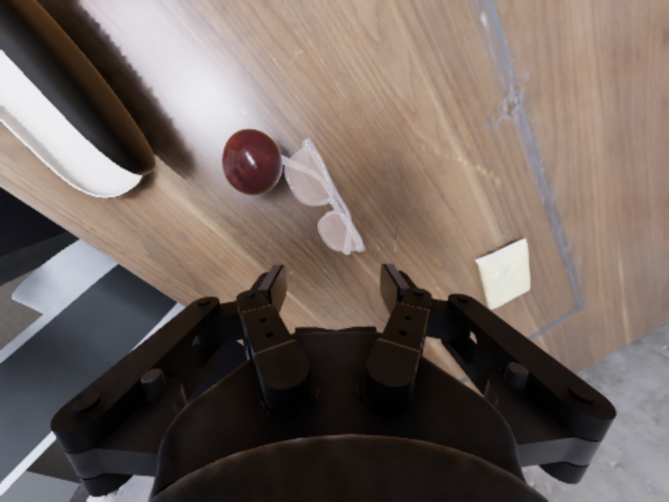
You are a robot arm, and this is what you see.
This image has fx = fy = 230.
The red ball is roughly 2 inches across.
The yellow sponge is approximately 3 inches in width.
The estimated depth of the red ball from the camera is 8 inches.
From the look of it, the clear glasses located at [312, 186] are 10 inches from the camera.
Relative to the camera, the yellow sponge sits at a depth of 14 inches.
